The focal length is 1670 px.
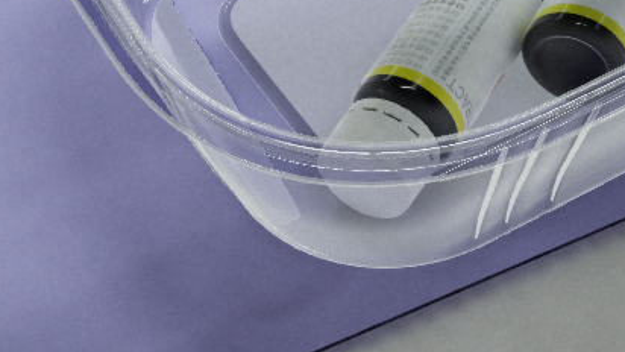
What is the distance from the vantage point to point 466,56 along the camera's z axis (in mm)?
340

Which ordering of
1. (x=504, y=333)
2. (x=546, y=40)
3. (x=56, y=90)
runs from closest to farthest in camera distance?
(x=504, y=333) → (x=546, y=40) → (x=56, y=90)

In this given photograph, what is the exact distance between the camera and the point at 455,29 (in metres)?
0.342

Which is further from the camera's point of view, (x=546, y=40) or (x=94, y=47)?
(x=94, y=47)

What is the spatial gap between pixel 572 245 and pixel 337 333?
5.2 cm

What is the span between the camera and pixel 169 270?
0.340 meters

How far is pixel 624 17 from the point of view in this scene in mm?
344

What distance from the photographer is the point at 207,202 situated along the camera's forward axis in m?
0.351

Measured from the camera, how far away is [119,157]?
0.362m

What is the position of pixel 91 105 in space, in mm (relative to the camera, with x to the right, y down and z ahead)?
(-49, -16, 373)

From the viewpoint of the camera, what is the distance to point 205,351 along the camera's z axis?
326mm

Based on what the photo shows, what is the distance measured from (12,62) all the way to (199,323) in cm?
9.0

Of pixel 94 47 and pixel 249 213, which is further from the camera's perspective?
pixel 94 47

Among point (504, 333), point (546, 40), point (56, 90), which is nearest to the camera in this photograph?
point (504, 333)

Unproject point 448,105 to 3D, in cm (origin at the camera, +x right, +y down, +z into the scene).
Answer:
(2.7, -1.4, 33.4)

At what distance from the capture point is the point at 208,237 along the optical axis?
0.345m

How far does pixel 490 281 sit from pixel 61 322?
0.086 metres

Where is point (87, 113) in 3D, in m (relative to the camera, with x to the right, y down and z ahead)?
(-0.050, -0.014, 0.371)

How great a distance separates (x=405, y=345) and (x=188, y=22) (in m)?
0.104

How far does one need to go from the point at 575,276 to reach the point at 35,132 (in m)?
0.123

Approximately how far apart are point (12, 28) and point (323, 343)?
0.120 metres

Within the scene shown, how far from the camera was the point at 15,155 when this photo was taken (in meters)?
0.365
